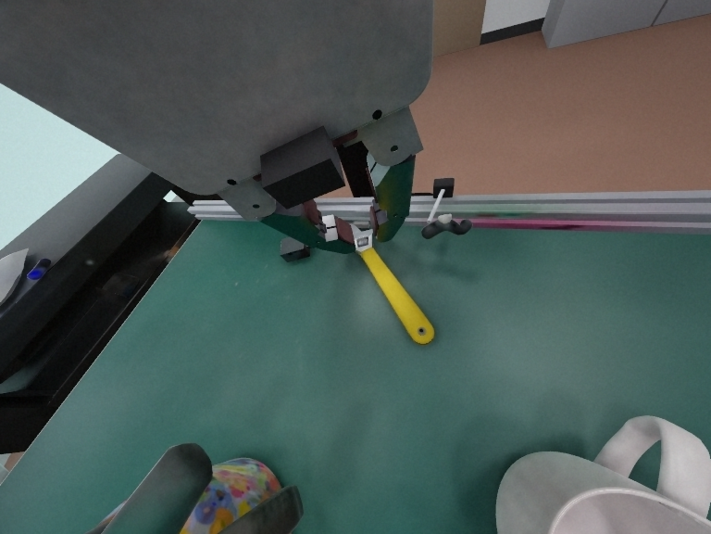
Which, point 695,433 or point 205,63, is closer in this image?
point 205,63

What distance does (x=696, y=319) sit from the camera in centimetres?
17.8

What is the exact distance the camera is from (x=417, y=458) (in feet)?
0.595

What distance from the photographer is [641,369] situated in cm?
17.2

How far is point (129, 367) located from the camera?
31.7cm

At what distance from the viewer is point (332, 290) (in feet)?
0.947

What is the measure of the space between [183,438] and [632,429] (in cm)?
39.0

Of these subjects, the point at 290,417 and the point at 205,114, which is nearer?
the point at 205,114

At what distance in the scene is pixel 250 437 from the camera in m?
0.225

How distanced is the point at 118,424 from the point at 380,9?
470 mm

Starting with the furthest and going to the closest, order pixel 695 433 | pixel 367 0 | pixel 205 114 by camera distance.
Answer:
pixel 695 433
pixel 205 114
pixel 367 0

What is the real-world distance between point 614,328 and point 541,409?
0.326 ft

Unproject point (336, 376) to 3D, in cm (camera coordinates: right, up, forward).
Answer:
(-2.1, -11.9, 23.2)

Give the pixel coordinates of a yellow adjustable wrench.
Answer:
(389, 282)

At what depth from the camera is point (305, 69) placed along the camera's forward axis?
3.52 inches

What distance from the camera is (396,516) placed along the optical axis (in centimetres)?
16.8

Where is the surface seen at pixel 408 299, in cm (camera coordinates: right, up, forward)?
(6.1, -3.7, 24.4)

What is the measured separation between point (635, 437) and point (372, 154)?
0.234 meters
